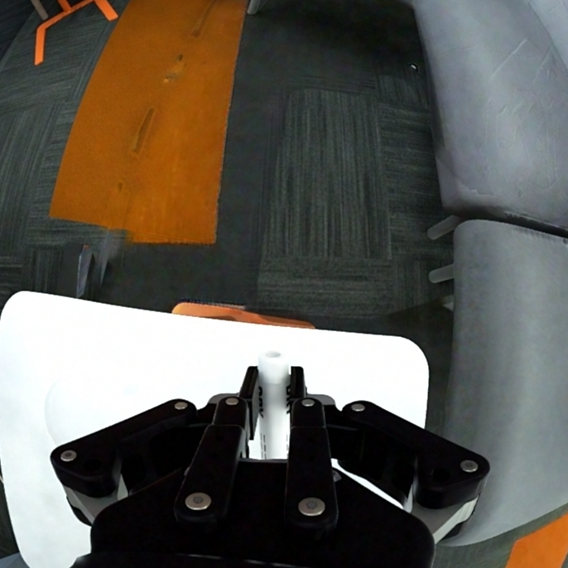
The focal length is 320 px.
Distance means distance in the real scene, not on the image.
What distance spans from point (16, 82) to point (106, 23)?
514 millimetres

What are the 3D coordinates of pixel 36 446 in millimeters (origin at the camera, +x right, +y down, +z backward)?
(-235, 156, -213)

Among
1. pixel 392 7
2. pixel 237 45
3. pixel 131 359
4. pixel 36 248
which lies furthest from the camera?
pixel 392 7

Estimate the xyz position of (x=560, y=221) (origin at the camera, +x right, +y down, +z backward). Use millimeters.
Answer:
(615, -134, -514)

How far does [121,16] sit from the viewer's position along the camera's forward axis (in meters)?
0.99

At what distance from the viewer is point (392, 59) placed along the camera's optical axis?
3.370ft

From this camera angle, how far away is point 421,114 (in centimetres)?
99.7

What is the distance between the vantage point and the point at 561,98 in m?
0.56

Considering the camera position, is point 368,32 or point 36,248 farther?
point 368,32

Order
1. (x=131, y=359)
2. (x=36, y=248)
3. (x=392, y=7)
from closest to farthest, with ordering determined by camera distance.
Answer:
(x=131, y=359), (x=36, y=248), (x=392, y=7)

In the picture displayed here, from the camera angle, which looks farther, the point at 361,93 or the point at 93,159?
the point at 361,93

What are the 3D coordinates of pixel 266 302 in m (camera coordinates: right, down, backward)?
(-0.049, 0.051, -0.881)

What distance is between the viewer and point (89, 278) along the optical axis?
2.804ft

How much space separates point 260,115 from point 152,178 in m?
0.40

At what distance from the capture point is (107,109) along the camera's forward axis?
92.5 centimetres

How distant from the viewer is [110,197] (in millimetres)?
888

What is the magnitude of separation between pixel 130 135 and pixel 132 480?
1.11m

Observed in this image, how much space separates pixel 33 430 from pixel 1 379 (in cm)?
6.0

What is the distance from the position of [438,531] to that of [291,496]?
1.58 inches

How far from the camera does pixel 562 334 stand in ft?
1.52

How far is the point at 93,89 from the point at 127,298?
0.85 meters

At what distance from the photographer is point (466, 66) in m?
0.54

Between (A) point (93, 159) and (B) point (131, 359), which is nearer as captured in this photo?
(B) point (131, 359)
